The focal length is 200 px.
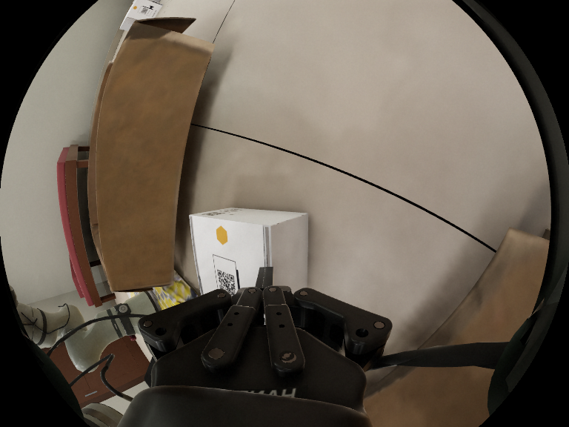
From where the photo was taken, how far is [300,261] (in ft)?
0.704

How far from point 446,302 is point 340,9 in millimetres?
376

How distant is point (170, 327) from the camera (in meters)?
0.072

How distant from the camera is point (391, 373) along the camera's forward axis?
0.137 meters

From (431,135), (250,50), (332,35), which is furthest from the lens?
(250,50)

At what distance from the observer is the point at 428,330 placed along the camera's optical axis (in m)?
0.160

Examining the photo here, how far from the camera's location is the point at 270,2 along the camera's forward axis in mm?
197

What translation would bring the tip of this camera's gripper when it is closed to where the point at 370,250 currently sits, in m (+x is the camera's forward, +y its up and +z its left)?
(0.033, 0.014, -0.104)

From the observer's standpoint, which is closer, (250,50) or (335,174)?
(335,174)

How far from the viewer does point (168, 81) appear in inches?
8.15

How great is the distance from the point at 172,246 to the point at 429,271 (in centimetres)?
40.0

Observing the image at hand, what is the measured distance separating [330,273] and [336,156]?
0.427 feet

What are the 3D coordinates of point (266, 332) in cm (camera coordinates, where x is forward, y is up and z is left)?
(7.8, -5.3, 0.8)

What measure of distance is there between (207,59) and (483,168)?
0.371 metres

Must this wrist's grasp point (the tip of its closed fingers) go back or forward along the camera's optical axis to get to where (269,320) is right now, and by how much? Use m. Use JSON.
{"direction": "back", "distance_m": 0.081}

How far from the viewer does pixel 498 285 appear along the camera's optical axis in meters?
0.078

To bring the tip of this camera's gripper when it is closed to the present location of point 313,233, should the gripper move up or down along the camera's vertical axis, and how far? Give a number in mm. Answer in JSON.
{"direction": "up", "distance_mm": 30}

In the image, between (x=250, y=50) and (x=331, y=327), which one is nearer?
(x=331, y=327)

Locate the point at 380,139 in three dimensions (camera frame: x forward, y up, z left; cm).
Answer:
(17.1, 7.2, -9.4)

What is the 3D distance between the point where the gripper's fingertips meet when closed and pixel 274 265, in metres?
0.014

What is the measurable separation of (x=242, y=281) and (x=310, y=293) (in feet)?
0.340

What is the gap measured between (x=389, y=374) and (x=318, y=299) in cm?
15.7

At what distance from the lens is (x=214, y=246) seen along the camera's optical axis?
0.676ft

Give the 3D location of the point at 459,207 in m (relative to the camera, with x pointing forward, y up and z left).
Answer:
(0.137, 0.005, -0.166)

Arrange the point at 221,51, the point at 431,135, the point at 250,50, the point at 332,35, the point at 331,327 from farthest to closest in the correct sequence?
the point at 221,51, the point at 250,50, the point at 332,35, the point at 431,135, the point at 331,327

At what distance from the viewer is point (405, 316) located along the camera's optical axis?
17.5 centimetres

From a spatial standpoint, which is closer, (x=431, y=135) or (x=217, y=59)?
(x=431, y=135)
